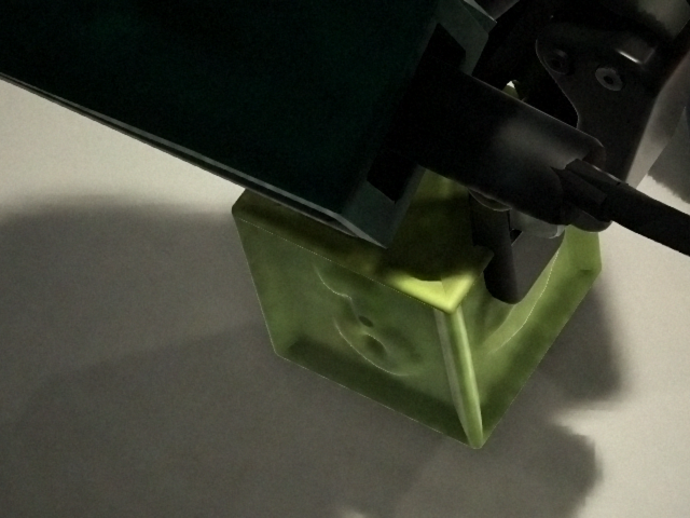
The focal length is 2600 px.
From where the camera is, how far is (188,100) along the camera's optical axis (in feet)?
1.139

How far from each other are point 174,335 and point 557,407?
0.096m

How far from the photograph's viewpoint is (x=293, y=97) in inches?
13.43

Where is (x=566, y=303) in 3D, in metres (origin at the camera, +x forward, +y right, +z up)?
(0.566, 0.048, -0.010)

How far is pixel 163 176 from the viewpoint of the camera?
65.8 centimetres

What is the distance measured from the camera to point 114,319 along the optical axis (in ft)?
2.078

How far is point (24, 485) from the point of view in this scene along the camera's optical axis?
60.8 cm

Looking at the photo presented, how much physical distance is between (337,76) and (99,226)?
0.319 meters

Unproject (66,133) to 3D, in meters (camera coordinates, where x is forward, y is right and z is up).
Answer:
(0.672, -0.072, 0.033)

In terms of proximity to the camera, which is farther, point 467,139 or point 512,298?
point 512,298

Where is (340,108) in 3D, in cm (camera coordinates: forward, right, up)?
(33.8, -0.1, 2.0)

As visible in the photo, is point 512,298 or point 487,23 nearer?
point 487,23

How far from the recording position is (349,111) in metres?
0.338

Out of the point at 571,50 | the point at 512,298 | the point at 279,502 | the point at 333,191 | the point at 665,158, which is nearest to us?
the point at 333,191

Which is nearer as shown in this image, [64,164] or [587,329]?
[587,329]

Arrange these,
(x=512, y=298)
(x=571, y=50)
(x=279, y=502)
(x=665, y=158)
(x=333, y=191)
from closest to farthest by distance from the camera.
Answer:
(x=333, y=191), (x=571, y=50), (x=512, y=298), (x=279, y=502), (x=665, y=158)

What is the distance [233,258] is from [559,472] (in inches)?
4.09

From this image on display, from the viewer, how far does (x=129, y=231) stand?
64.9 centimetres

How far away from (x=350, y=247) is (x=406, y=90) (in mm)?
183

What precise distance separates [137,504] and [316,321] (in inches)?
2.91

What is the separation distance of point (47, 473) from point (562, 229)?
165 mm

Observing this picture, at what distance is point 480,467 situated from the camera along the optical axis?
1.940ft

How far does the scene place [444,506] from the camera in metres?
0.587
